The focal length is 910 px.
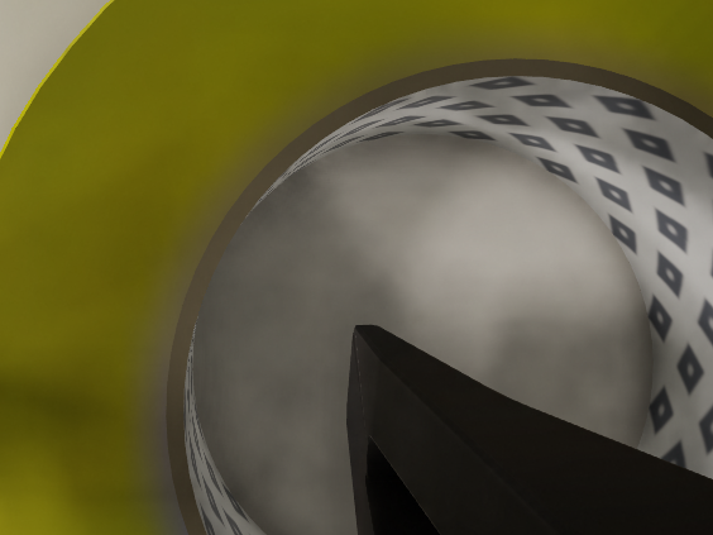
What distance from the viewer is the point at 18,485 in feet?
0.324

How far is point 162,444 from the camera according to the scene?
101mm

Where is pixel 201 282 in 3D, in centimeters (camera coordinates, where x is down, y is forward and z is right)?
(0.2, 10.2, -1.8)

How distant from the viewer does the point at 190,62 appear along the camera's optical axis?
0.102 meters

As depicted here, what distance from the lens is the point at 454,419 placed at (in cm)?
6.9

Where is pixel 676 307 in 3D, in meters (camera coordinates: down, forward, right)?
(0.006, 0.150, 0.049)

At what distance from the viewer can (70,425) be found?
0.100m

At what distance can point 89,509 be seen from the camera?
0.329 feet

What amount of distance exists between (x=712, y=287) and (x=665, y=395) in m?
0.025

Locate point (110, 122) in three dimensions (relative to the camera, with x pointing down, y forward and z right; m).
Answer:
(-0.017, 0.100, -0.028)

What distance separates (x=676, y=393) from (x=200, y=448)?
7.6 centimetres

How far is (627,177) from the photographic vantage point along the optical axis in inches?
5.44

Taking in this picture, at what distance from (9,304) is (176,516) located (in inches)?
1.21

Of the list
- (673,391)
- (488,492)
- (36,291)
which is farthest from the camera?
(673,391)

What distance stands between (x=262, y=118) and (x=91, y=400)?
38 millimetres

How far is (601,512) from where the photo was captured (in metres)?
0.052

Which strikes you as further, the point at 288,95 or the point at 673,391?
the point at 673,391

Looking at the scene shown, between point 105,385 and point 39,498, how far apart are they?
1.5 cm

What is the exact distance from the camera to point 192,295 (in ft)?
0.334

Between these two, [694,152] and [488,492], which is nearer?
[488,492]

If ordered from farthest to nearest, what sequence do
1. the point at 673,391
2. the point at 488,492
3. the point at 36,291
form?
the point at 673,391, the point at 36,291, the point at 488,492

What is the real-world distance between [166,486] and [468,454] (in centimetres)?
4.9
